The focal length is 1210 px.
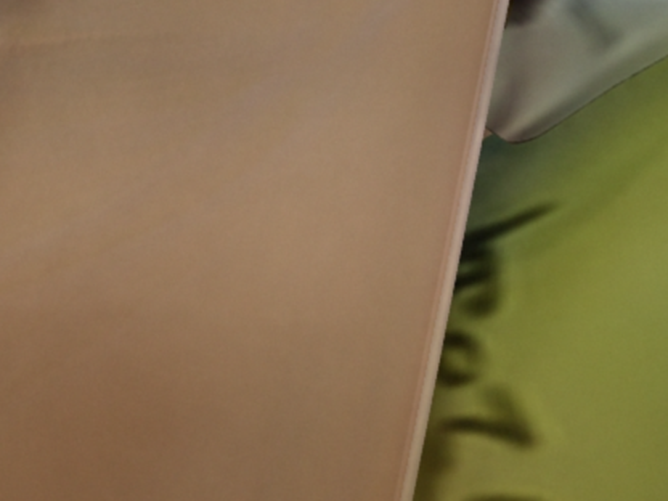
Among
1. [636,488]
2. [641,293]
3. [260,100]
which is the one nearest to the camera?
[636,488]

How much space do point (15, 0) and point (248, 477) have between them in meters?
0.12

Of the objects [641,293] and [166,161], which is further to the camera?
[166,161]

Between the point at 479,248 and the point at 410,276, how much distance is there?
2.3 centimetres

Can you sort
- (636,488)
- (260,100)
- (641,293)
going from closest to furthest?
(636,488)
(641,293)
(260,100)

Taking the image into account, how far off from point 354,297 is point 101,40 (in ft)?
0.27

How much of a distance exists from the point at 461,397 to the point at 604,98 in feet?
0.19

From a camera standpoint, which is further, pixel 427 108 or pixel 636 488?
pixel 427 108

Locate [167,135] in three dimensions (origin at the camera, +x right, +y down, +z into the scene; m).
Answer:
(-0.030, -0.021, 0.220)

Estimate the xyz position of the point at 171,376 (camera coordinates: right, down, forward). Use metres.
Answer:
(-0.027, 0.020, 0.196)

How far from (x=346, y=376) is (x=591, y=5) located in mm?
79

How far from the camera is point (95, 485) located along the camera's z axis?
0.19m

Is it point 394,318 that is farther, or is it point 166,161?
point 166,161

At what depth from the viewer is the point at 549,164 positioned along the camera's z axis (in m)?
0.21

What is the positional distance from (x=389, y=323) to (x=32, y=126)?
87 millimetres

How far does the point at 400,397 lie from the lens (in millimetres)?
182

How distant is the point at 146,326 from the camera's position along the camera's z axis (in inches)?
7.96

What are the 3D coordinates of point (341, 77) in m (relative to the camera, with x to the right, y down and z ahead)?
(0.001, -0.030, 0.213)

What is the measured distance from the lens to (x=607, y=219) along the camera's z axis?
0.658 feet

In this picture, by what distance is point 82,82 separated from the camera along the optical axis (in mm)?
233

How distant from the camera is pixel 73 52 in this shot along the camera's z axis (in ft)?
0.78

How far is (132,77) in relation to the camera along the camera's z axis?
22.9 centimetres

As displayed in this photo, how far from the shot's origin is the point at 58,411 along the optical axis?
200 mm
